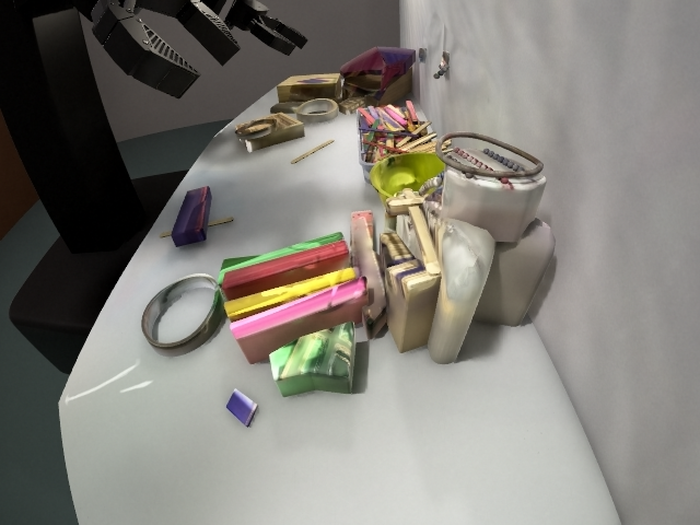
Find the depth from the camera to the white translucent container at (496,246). 0.226 meters.
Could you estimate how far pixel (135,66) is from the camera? 0.167 meters or so.
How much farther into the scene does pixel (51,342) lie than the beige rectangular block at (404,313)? Roughly 0.265 meters farther from the camera.
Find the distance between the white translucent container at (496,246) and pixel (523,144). I'd say 0.111 meters.
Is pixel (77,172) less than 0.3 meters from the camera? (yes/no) no
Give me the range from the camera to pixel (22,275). Looks like 1.069 meters.
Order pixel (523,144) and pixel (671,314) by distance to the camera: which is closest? Pixel (671,314) is closest.
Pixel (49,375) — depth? Around 0.703 meters.
